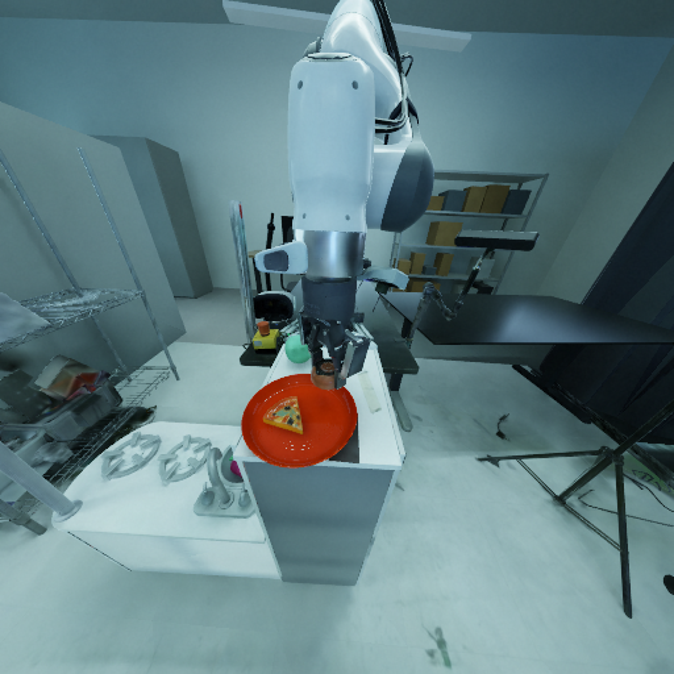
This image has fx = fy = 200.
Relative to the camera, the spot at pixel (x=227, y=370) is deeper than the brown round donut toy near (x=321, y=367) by 52.9 inches.
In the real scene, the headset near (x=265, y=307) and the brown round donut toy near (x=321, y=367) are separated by 23.8 inches, point to point.
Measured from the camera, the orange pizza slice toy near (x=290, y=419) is 12.1 inches away.
